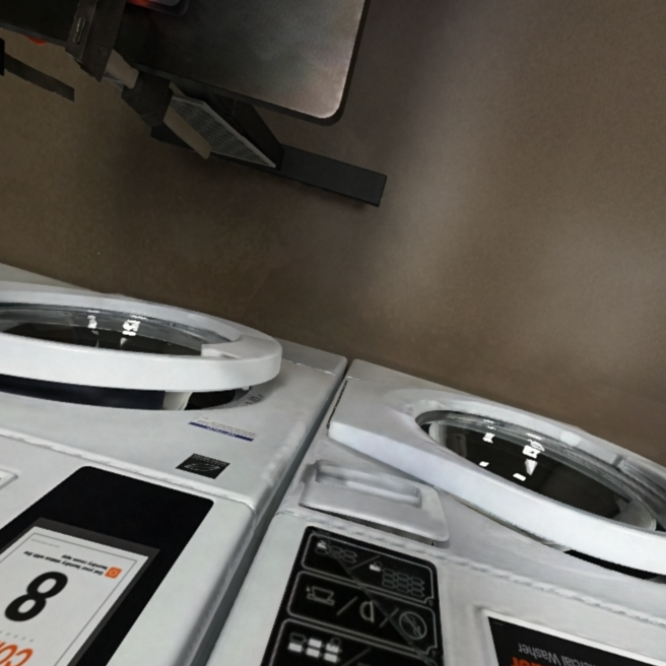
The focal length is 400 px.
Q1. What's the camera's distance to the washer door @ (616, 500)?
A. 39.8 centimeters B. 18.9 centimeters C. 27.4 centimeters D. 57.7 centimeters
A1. D

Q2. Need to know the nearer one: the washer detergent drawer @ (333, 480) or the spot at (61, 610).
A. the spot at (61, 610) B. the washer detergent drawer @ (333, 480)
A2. A

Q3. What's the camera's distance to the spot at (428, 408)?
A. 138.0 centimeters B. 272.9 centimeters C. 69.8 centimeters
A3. C

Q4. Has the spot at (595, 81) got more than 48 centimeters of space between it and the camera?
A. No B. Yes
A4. B

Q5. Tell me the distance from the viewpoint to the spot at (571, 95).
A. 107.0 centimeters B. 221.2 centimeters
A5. A

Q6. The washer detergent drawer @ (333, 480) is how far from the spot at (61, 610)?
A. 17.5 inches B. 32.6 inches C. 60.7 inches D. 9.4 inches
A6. D

